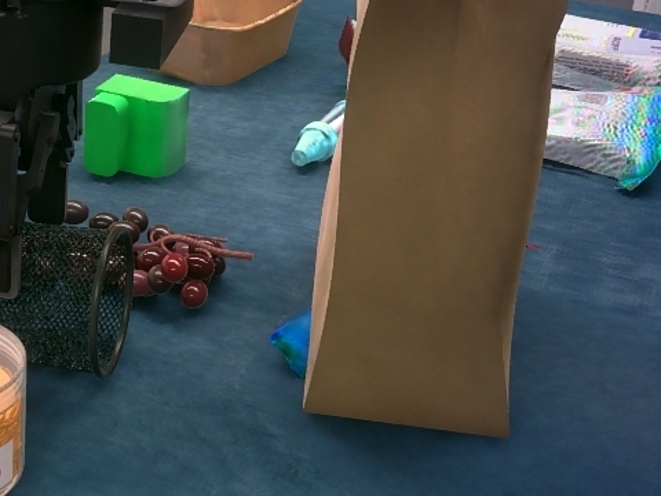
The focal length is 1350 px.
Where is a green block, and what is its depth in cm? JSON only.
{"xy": [150, 143], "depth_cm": 101.0}
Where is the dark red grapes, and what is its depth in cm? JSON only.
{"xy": [163, 262], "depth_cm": 82.9}
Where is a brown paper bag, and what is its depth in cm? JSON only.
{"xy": [386, 307], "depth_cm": 72.4}
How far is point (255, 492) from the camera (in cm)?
69.1
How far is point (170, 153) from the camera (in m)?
1.019
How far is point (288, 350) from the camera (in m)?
0.792
